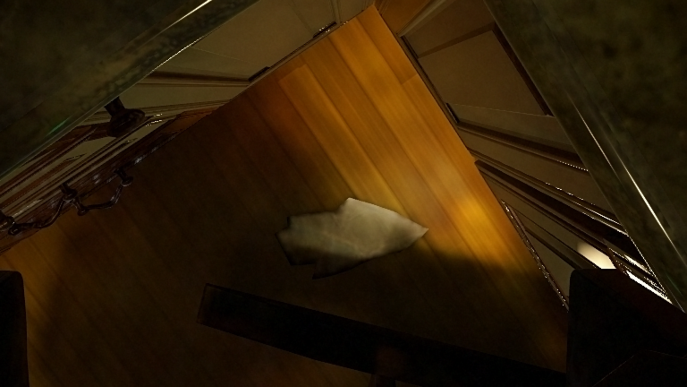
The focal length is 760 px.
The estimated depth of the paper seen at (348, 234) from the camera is 1.3 metres.
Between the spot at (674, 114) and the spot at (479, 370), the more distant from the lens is the spot at (479, 370).
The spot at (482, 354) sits 1.3 metres from the camera.
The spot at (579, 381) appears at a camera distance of 0.1 metres.
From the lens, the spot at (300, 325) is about 1.2 metres away.
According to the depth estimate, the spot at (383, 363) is 1.2 metres from the camera.
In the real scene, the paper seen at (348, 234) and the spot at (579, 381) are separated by 1.2 metres, point to point.
